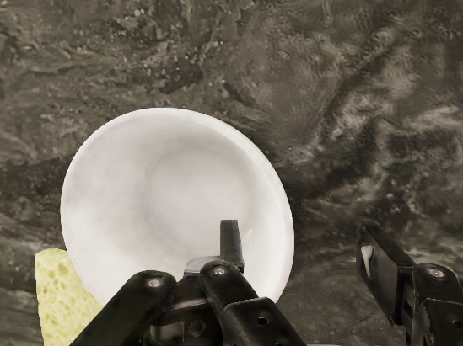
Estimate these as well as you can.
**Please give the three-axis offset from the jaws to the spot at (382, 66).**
1.9 inches to the right, 2.8 inches up and 1.9 inches forward.

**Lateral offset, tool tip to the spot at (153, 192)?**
2.8 inches to the left.

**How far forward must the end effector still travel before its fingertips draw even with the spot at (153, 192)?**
2.8 inches.

